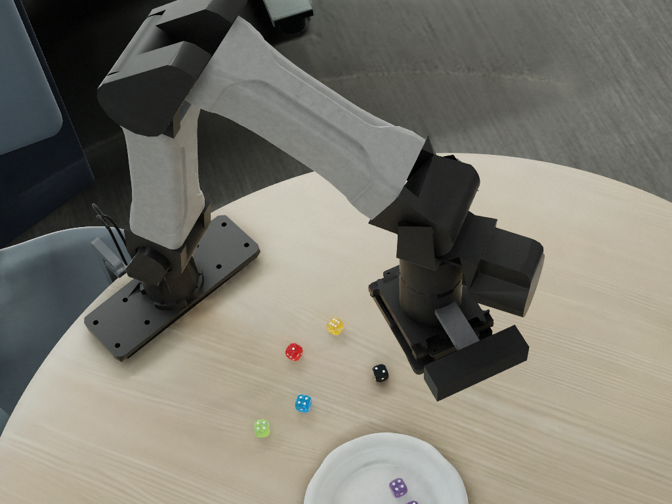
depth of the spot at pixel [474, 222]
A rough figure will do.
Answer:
1.0 meters
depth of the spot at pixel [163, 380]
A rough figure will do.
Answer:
1.3 meters
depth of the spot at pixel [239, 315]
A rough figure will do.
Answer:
1.3 meters
